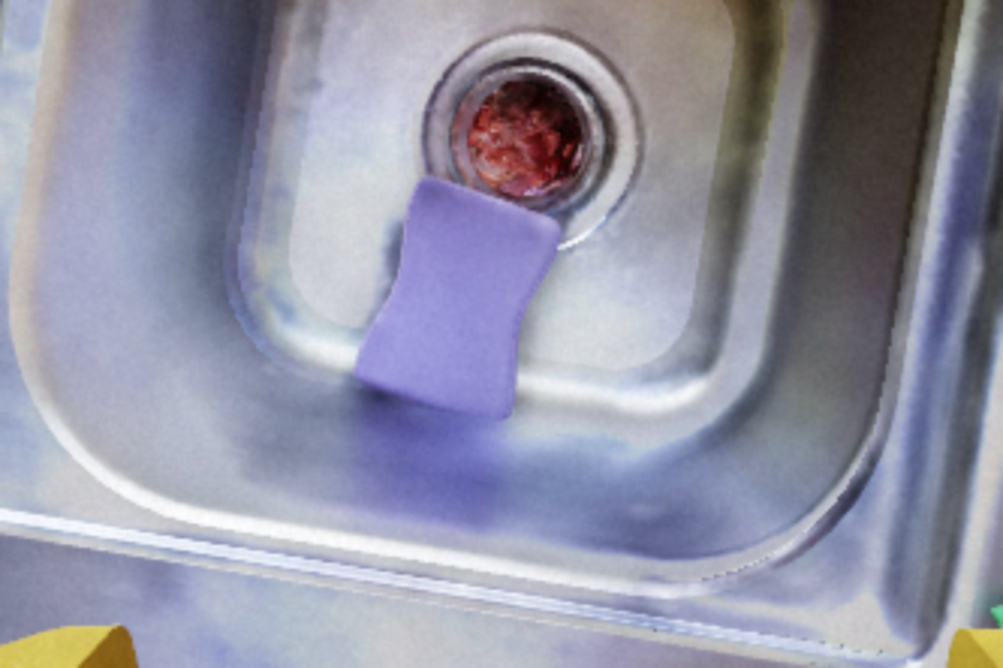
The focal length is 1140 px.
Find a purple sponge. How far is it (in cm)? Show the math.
Position in the image: (423, 338)
Opposite edges: (426, 406), (495, 199)
Size in pixels = sqrt((495 - 426)**2 + (406 - 199)**2) = 218 px
Physical size ~ 10.1 cm
Depth = focal length * physical size / size in pixels = 1140 * 10.1 / 218 = 52.8 cm
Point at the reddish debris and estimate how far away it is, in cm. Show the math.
Position in the image: (522, 130)
Opposite edges: (473, 124), (580, 155)
Size in pixels = sqrt((580 - 473)**2 + (155 - 124)**2) = 111 px
Physical size ~ 5.6 cm
Depth = focal length * physical size / size in pixels = 1140 * 5.6 / 111 = 57.5 cm
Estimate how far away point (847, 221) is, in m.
0.437
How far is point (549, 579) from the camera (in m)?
0.385
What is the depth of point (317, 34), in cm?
54.6
